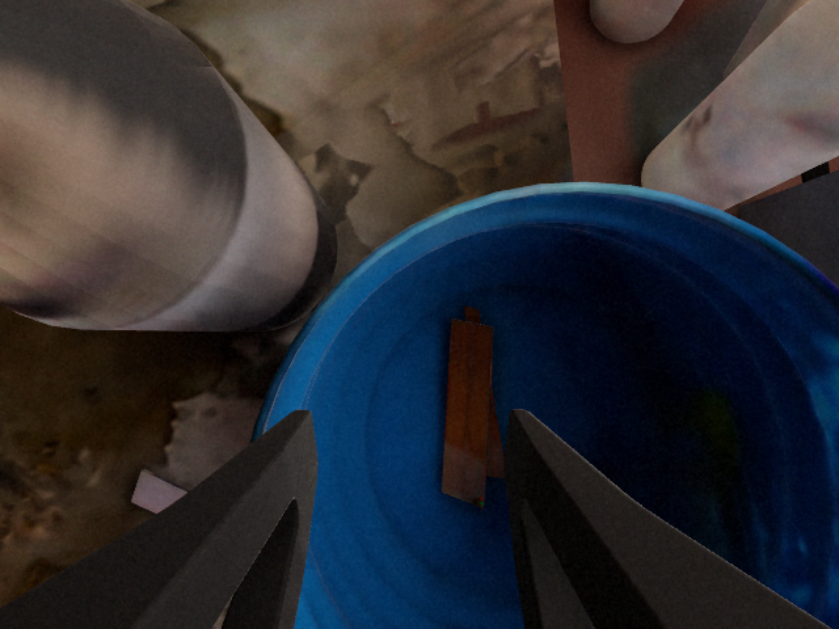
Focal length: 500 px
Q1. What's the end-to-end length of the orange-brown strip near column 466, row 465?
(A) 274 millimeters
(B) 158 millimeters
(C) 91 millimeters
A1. C

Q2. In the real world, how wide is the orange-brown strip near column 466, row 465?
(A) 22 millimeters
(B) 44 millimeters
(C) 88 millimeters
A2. A

